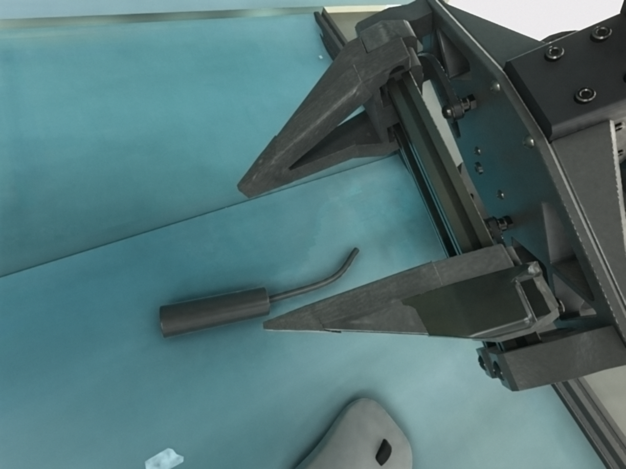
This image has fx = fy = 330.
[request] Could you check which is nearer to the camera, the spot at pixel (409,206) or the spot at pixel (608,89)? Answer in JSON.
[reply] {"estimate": "spot at pixel (608,89)"}
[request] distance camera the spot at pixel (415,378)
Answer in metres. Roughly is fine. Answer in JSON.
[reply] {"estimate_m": 0.26}
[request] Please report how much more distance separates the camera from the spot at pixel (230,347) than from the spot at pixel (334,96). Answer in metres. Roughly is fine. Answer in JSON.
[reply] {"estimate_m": 0.10}
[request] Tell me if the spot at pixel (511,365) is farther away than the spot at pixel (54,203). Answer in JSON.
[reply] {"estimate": false}
